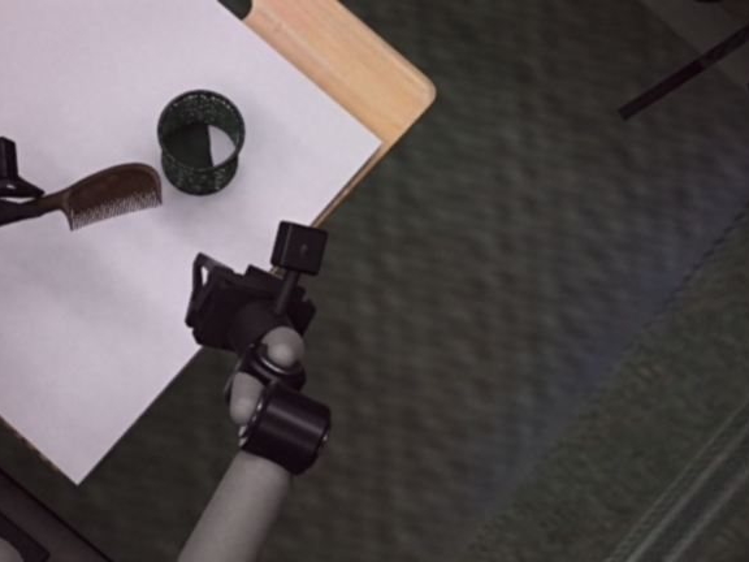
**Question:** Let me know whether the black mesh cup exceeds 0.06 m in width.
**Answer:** yes

